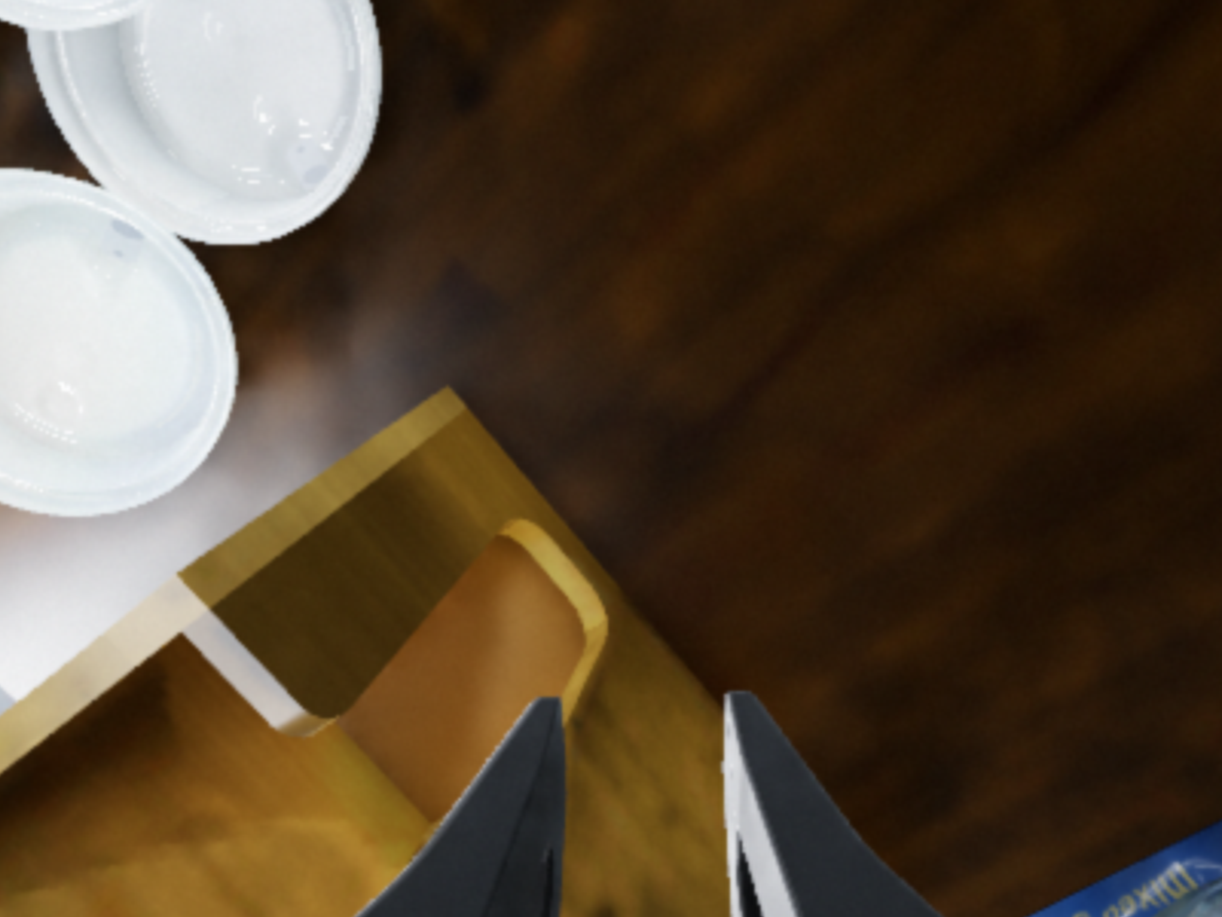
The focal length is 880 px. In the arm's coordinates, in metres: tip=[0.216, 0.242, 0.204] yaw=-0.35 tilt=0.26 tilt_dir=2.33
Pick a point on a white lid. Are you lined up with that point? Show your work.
White lid: at (16, 362)
Spot straight below the gripper: (764, 391)
Gap right in the picture: about -0.203 m
Gap up in the picture: about 0.005 m
Picture right, in the arm's axes = (cos(yaw), sin(yaw)) = (cos(-0.35), sin(-0.35)) = (0.939, -0.343)
Picture up, in the arm's axes = (-sin(yaw), cos(yaw)) = (0.343, 0.939)
Move = gap right * picture right + gap up * picture up = -0.203 * (0.939, -0.343) + 0.005 * (0.343, 0.939) = (-0.189, 0.074) m
Target = tip + move = (0.216, 0.242) + (-0.189, 0.074) = (0.027, 0.316) m
Length of the move = sqrt((-0.189)^2 + 0.074^2) = 0.203 m
Lined up (within 0.02 m)? 0.203 >= 0.02, so no
